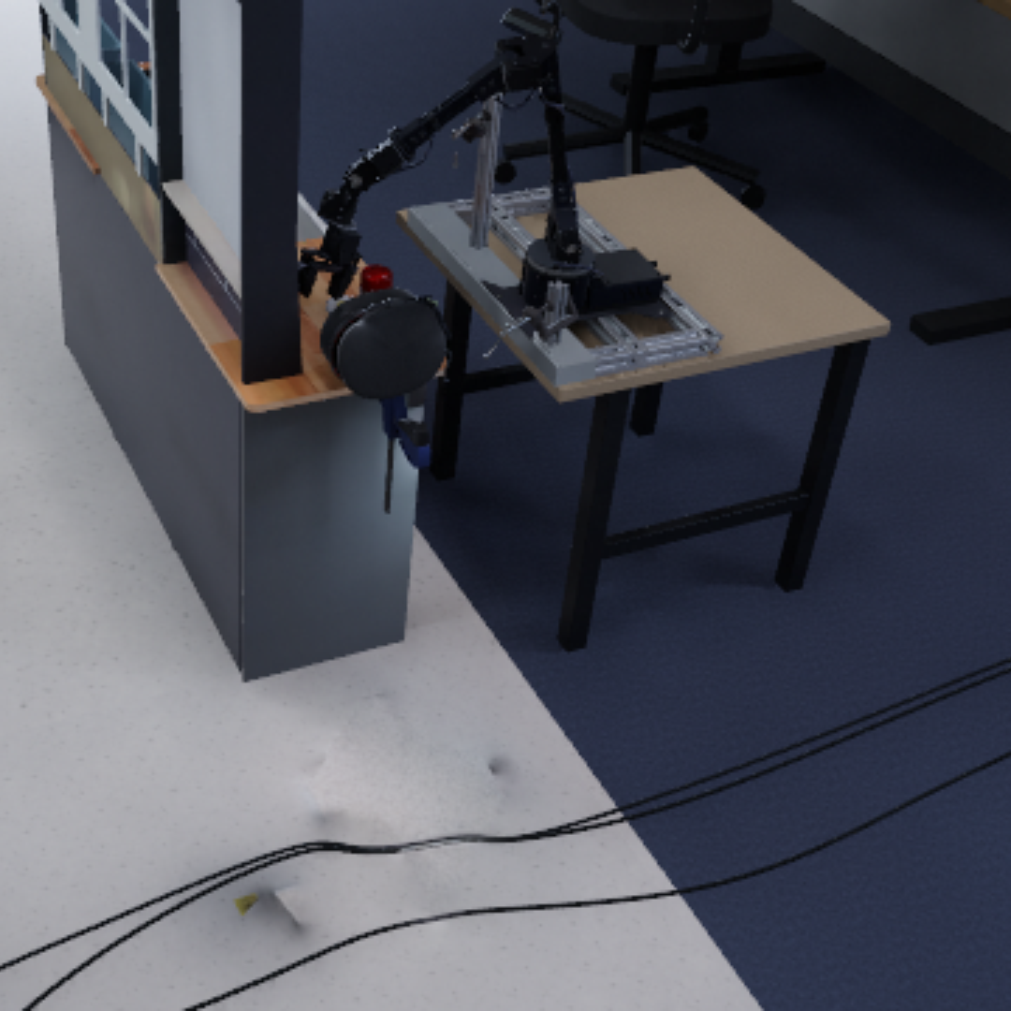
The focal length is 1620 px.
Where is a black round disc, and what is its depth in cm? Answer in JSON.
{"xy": [369, 332], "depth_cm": 204.8}
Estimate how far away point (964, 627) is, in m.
2.64
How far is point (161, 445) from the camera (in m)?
2.58
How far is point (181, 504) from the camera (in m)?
2.54
